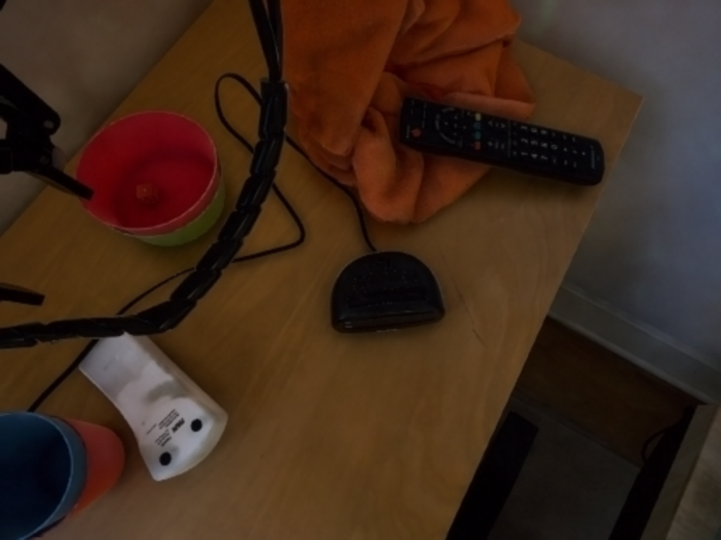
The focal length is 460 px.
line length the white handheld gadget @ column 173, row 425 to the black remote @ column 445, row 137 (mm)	335
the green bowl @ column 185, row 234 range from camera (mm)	409
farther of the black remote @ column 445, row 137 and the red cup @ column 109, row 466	black remote
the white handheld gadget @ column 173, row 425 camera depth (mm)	348
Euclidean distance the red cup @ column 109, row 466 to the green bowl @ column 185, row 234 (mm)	192
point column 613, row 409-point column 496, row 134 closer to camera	point column 496, row 134
